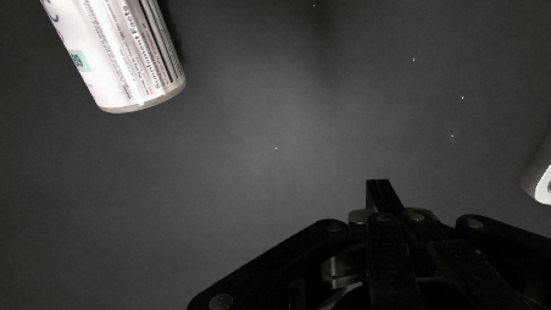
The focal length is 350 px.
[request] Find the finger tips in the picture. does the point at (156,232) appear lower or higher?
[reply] In the picture, the point at (156,232) appears lower than the finger tips.
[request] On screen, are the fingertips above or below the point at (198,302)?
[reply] In the photo, the fingertips are above the point at (198,302).
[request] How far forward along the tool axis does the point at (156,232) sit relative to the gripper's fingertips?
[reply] I'd say 10.0 centimetres.
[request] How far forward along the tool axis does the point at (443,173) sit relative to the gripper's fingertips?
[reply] I'd say 13.8 centimetres.
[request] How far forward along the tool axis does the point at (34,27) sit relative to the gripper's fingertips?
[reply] I'd say 6.3 centimetres.
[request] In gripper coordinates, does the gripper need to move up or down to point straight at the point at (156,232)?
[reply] For pointing at the point at (156,232), the required vertical shift in the end effector's frame is down.
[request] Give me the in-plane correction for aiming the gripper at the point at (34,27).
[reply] Roughly 18.9 centimetres to the left and 7.7 centimetres up.
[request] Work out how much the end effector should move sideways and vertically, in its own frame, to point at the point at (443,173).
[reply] The alignment correction needed for the point at (443,173) in the gripper's own frame is 8.8 centimetres to the right and 4.3 centimetres down.
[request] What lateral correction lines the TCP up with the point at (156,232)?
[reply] From here, 16.1 centimetres to the left.
